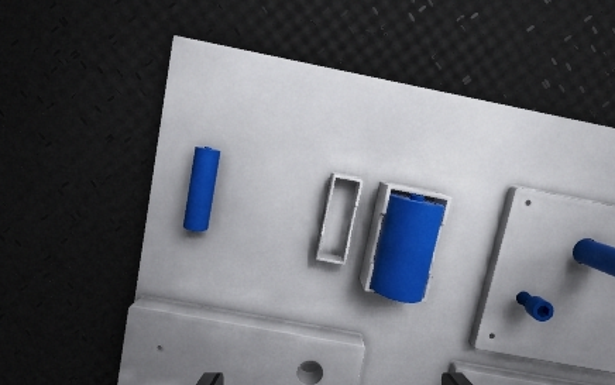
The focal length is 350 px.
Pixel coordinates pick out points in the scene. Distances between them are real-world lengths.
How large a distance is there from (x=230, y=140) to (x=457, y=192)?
14.9 cm

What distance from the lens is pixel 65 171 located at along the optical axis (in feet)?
0.752

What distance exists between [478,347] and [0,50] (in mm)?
358

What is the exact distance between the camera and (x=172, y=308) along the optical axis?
0.737 ft

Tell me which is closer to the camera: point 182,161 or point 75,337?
point 182,161

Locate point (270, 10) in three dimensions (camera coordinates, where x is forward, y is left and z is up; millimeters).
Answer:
(217, 23, 113)

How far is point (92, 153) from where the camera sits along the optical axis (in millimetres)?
228

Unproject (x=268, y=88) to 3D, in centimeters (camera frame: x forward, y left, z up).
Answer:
(21.6, 2.4, 6.5)

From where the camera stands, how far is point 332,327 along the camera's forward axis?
0.771 feet

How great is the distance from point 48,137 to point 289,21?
0.170m

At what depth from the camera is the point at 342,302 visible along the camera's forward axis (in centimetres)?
23.3

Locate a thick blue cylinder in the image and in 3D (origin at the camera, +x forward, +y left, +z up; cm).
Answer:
(406, 224), at (19.5, -5.6, -1.8)

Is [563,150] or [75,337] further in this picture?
[75,337]

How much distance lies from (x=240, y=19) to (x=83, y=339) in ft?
0.777

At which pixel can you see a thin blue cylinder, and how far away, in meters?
(201, 216), 0.211 meters

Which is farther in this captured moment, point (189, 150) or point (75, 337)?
point (75, 337)

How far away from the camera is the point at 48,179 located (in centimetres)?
23.0

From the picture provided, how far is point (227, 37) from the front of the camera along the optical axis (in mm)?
219

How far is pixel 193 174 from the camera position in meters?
0.208
